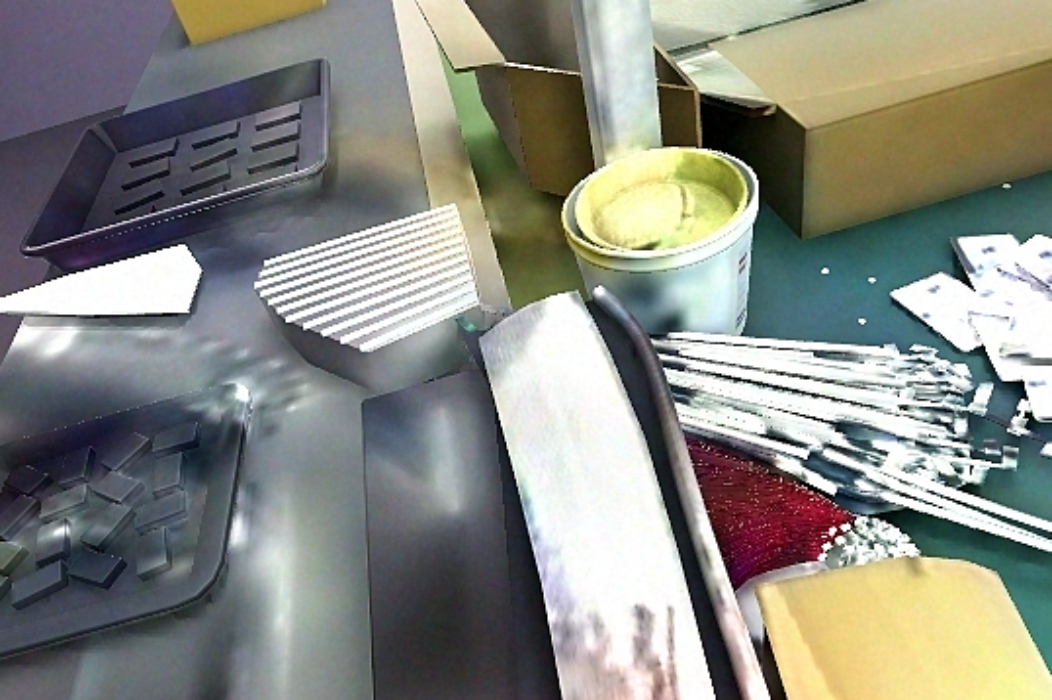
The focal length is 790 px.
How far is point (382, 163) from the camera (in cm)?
87.9
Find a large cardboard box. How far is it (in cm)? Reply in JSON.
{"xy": [904, 94], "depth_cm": 56.0}
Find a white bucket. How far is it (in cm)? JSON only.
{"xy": [699, 284], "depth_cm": 49.5}
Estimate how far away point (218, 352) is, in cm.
68.7
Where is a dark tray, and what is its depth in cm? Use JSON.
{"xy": [173, 147], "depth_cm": 101.9}
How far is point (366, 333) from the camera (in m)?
0.58
